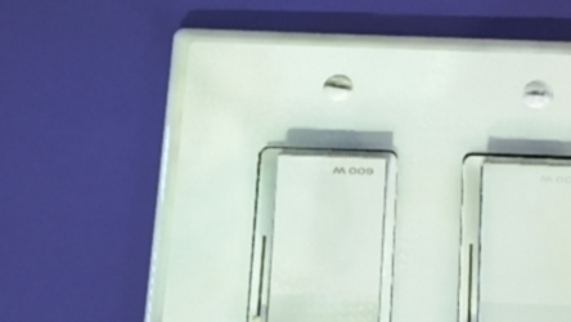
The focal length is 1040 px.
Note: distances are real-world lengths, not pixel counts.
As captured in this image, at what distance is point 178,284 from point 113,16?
2.74 inches

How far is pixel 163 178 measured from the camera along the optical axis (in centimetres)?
24.1

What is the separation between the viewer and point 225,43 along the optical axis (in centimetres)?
24.8

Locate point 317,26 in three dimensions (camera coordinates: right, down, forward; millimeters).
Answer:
(8, -32, 253)

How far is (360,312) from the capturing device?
224 mm

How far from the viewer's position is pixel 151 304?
23.2 centimetres

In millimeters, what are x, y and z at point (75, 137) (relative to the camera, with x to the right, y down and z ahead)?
(-49, -5, 251)

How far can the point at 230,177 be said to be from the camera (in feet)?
0.781

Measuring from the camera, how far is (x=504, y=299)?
0.221 m

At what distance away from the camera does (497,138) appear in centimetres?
23.4

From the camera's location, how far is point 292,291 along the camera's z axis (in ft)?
0.744

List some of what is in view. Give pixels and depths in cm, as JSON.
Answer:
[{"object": "light switch", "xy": [545, 210], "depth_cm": 22.4}]

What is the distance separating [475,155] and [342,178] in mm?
31
